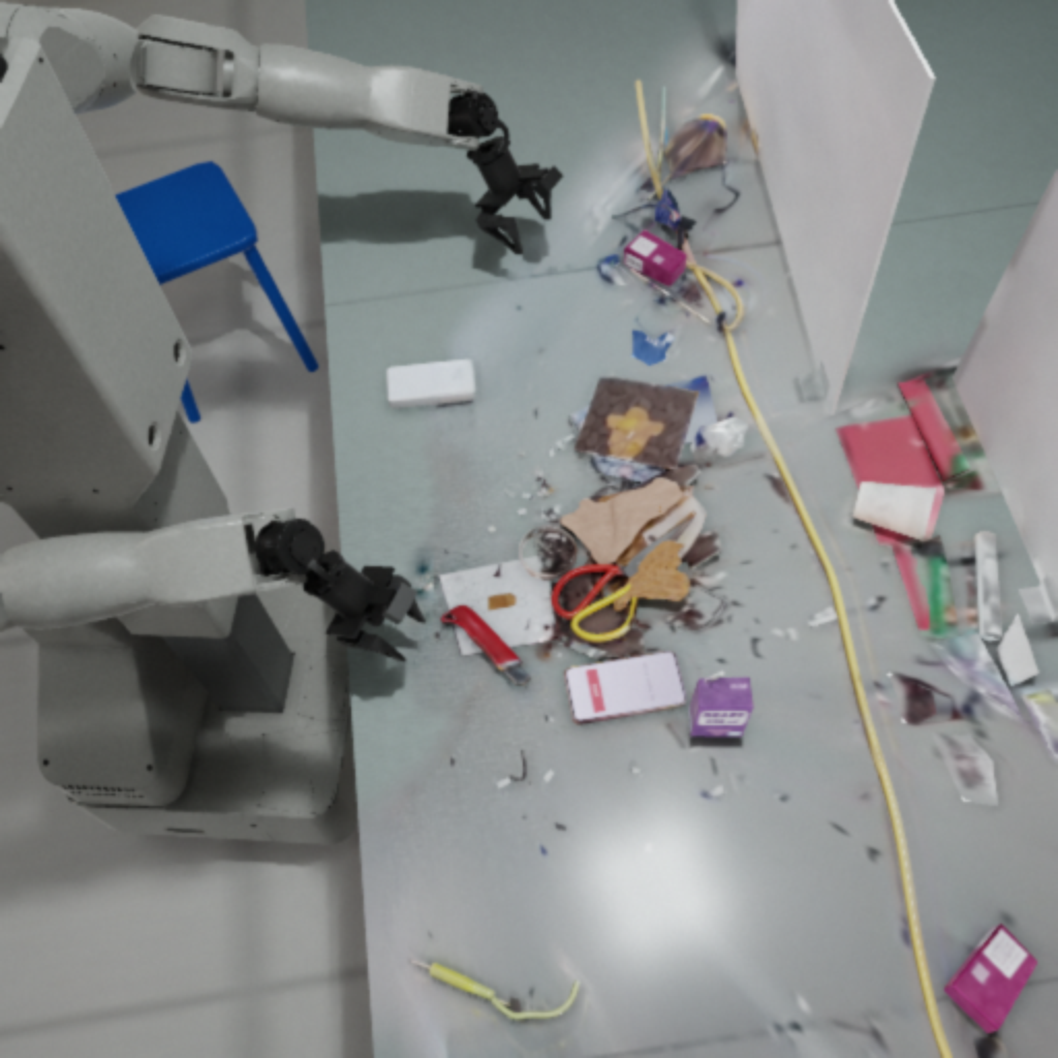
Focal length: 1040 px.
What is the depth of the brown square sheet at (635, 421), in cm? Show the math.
Real span ≈ 15.9 cm
Edges: (586, 412), (688, 431)
Span in the image = √((688 − 586)² + (431 − 412)²) = 104 px
Depth = focal length × real span ÷ span in the image = 1040 × 15.9 ÷ 104 = 159.0 cm
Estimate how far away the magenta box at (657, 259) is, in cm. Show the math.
Real span ≈ 10.2 cm
Edges: (629, 243), (681, 273)
Span in the image = √((681 − 629)² + (273 − 243)²) = 60 px
Depth = focal length × real span ÷ span in the image = 1040 × 10.2 ÷ 60 = 176.8 cm
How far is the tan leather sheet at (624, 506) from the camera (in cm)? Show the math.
Real span ≈ 14.6 cm
Edges: (584, 543), (658, 477)
Span in the image = √((658 − 584)² + (543 − 477)²) = 99 px
Depth = focal length × real span ÷ span in the image = 1040 × 14.6 ÷ 99 = 153.4 cm
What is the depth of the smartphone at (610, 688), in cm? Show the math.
Real span ≈ 15.3 cm
Edges: (568, 696), (681, 677)
Span in the image = √((681 − 568)² + (696 − 677)²) = 115 px
Depth = focal length × real span ÷ span in the image = 1040 × 15.3 ÷ 115 = 138.4 cm
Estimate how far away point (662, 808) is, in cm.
130.8
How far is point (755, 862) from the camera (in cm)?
127.0
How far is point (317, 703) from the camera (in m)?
1.92
